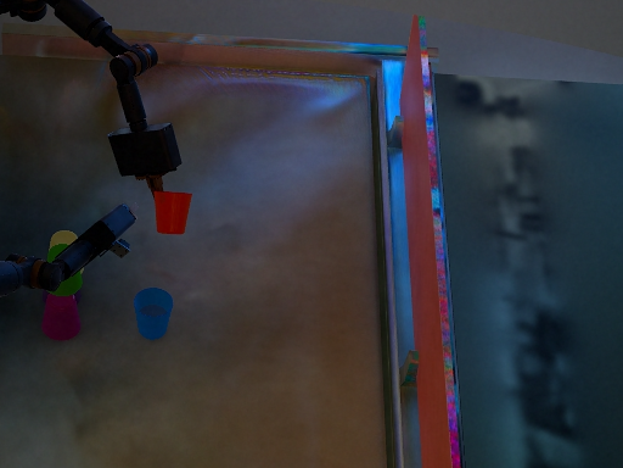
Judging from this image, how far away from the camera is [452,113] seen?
4.540 m

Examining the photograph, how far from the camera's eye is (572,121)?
4558 millimetres

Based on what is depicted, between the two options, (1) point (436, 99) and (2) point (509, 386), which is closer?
(2) point (509, 386)

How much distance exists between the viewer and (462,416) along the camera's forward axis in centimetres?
391.6

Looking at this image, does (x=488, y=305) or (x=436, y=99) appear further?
(x=436, y=99)

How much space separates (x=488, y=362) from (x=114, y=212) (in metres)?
0.856

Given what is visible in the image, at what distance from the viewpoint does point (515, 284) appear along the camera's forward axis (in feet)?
13.712

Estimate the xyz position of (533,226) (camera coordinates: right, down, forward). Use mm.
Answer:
(482, -17, 4307)

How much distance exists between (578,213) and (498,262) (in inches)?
9.79

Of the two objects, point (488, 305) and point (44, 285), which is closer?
point (44, 285)

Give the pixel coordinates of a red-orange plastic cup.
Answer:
[173,217]

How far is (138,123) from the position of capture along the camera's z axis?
158.77 inches

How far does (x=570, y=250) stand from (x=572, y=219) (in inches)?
3.72

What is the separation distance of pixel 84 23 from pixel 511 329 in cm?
107.6

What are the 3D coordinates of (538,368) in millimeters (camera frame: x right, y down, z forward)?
(459, 272, 4020)

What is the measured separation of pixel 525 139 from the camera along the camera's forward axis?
4500 millimetres

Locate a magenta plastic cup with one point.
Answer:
[63, 326]

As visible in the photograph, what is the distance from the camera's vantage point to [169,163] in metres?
4.022

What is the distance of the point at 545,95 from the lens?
15.133 ft

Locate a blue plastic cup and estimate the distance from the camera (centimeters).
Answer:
[150, 304], 402.1 centimeters
